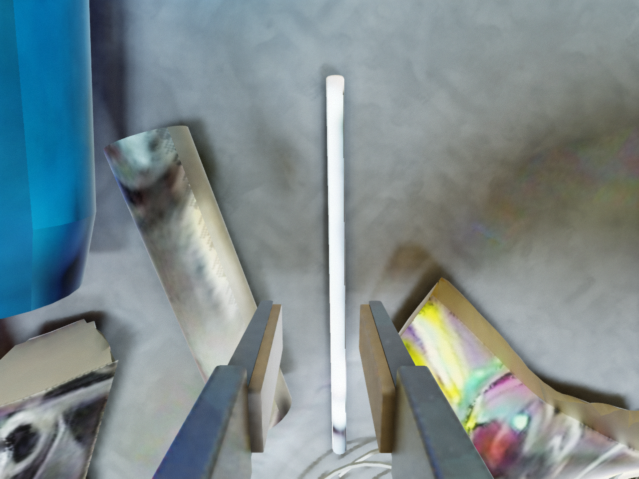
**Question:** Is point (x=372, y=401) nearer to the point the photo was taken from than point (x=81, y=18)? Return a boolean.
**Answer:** True

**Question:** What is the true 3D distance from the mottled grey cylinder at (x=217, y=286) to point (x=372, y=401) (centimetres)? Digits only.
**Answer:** 8

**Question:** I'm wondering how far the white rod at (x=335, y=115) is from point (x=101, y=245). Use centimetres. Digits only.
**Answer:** 13

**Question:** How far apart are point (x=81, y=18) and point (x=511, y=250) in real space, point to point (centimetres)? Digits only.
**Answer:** 21

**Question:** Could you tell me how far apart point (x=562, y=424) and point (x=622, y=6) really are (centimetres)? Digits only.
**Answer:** 19

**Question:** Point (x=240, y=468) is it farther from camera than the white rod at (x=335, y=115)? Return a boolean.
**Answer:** False

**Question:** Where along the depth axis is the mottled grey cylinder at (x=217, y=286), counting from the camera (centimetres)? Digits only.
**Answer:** 15

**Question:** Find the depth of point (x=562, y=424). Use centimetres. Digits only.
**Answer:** 18

